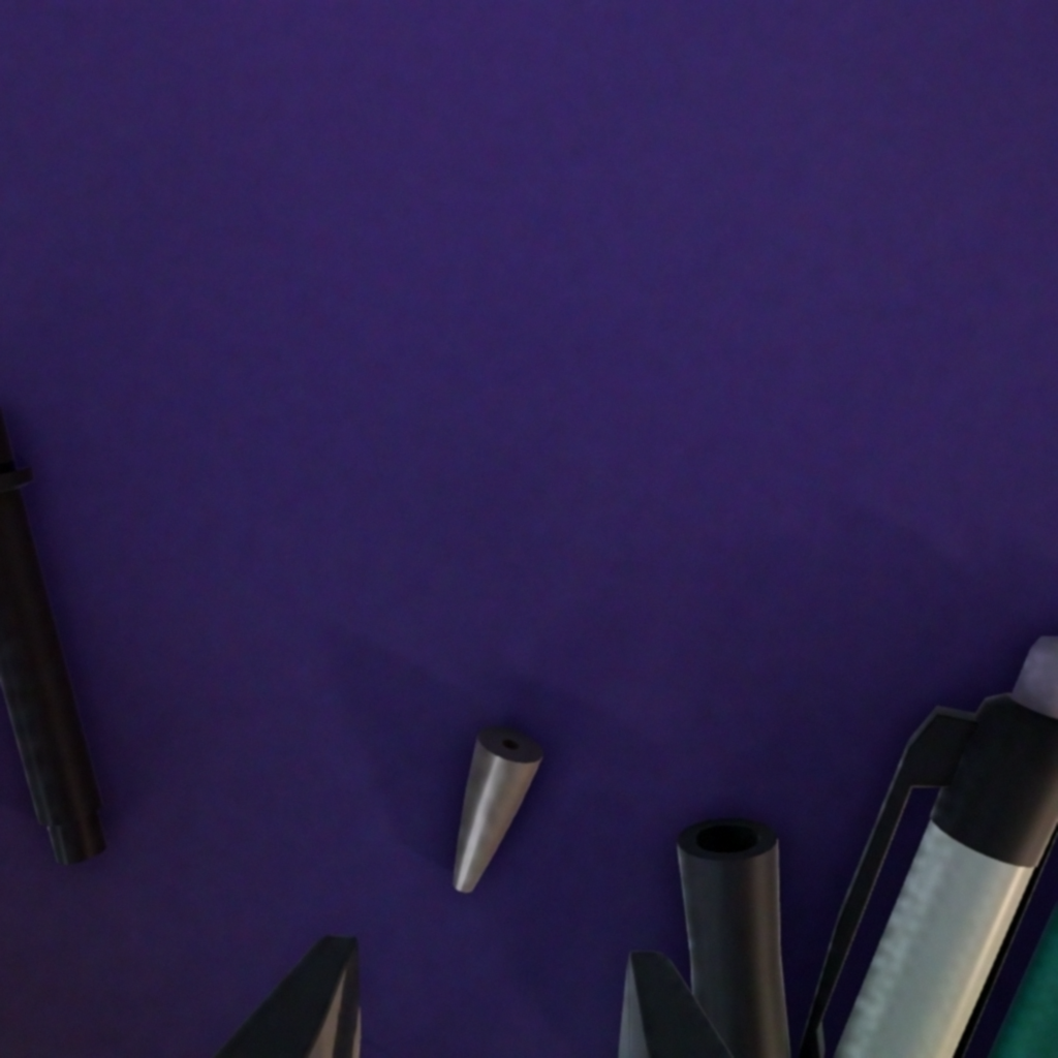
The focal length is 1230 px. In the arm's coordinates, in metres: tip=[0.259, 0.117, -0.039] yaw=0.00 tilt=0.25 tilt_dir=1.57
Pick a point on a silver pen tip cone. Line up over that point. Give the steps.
Silver pen tip cone: at (486, 816)
Going straight down, the gripper lands at: (506, 822)
Error right in the image ≈ -0.002 m
Error up in the image ≈ 0.004 m
Image right, in the arm's axes = (cos(yaw), sin(yaw)) = (cos(0.00), sin(0.00)) = (1.000, 0.000)
Image up, in the arm's axes = (-sin(yaw), cos(yaw)) = (0.000, 1.000)
Move = error right × image right + error up × image up = -0.002 × (1.000, 0.000) + 0.004 × (0.000, 1.000) = (-0.002, 0.004) m
Target = tip + move = (0.259, 0.117) + (-0.002, 0.004) = (0.257, 0.121) m
Length of the move = √((-0.002)² + 0.004²) = 0.004 m
Already lined up (within 0.02 m)? 0.004 < 0.02, so yes
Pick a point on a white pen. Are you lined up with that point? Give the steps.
White pen: at (958, 889)
Going straight down, the gripper lands at: (506, 822)
Error right in the image ≈ 0.049 m
Error up in the image ≈ 0.000 m
Image right, in the arm's axes = (cos(yaw), sin(yaw)) = (cos(0.00), sin(0.00)) = (1.000, 0.000)
Image up, in the arm's axes = (-sin(yaw), cos(yaw)) = (0.000, 1.000)
Move = error right × image right + error up × image up = 0.049 × (1.000, 0.000) + 0.000 × (0.000, 1.000) = (0.049, 0.000) m
Target = tip + move = (0.259, 0.117) + (0.049, 0.000) = (0.308, 0.117) m
Length of the move = √(0.049² + 0.000²) = 0.049 m
Lined up (within 0.02 m)? 0.049 ≥ 0.02, so no
